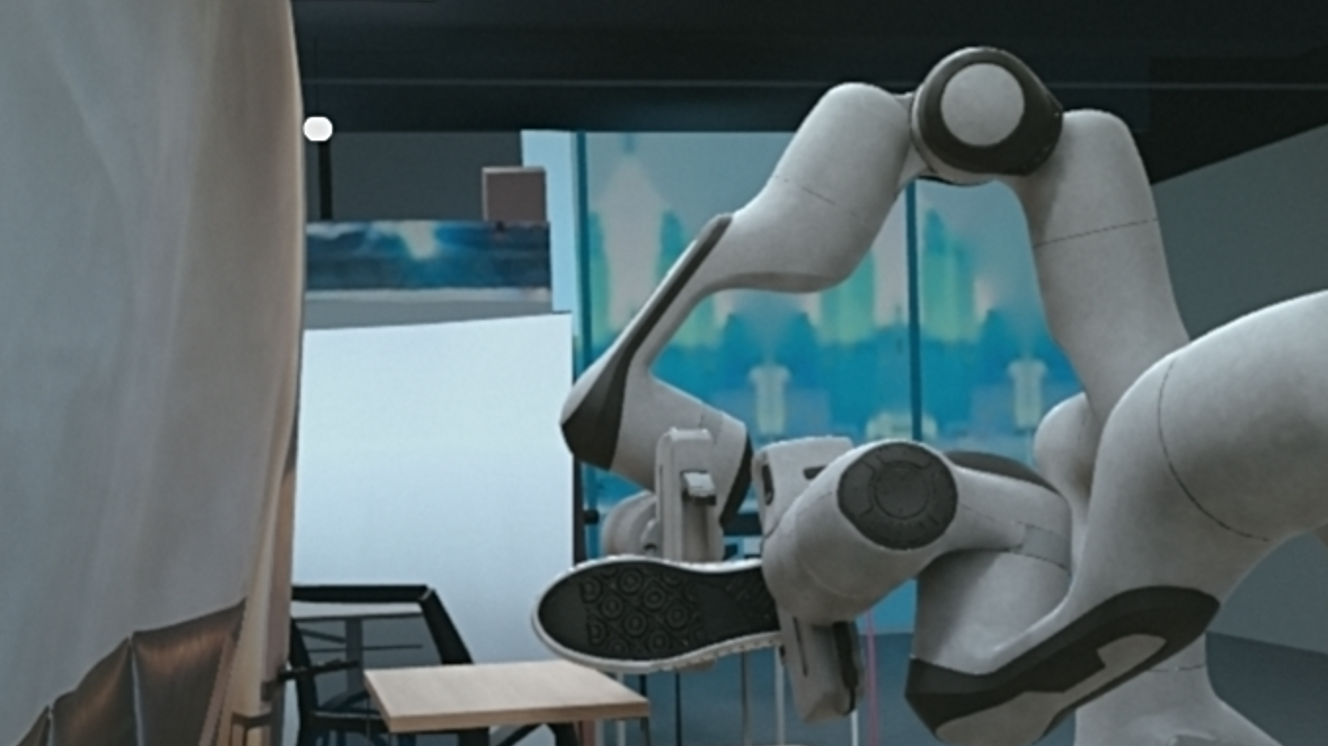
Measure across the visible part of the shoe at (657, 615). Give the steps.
Real size ≈ 8.2 cm
Edges: (657, 559), (657, 669)
Size in pixels = 669 − 559 = 110 px
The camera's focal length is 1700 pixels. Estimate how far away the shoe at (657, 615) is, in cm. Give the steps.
Depth = focal length × real size / size in pixels = 1700 × 8.2 / 110 = 126.7 cm
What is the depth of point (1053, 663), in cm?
95.1
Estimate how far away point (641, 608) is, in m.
1.240
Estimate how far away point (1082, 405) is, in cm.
153.2
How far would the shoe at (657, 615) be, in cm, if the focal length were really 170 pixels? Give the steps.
Depth = focal length × real size / size in pixels = 170 × 8.2 / 110 = 12.7 cm
